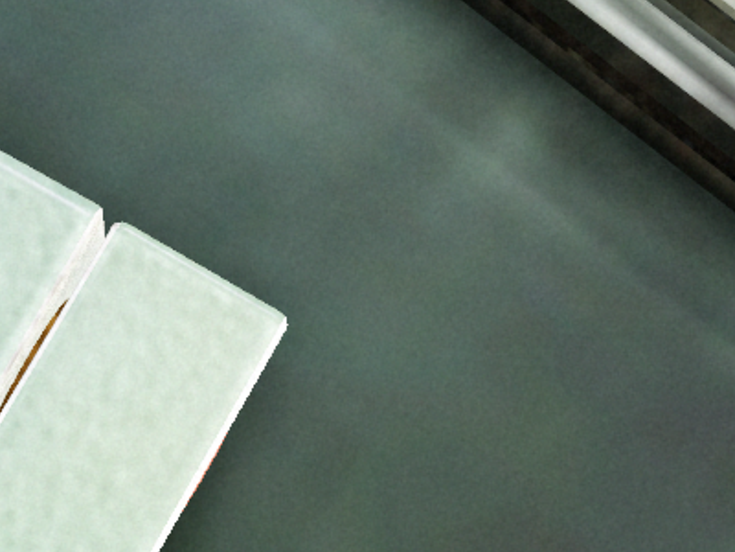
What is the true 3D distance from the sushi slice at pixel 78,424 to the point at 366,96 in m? 0.071 m
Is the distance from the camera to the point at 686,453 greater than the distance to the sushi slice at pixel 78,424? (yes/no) yes
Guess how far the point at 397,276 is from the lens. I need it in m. 0.166 m
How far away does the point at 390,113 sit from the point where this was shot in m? 0.169 m
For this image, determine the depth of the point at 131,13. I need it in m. 0.164 m
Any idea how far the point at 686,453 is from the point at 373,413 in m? 0.045 m
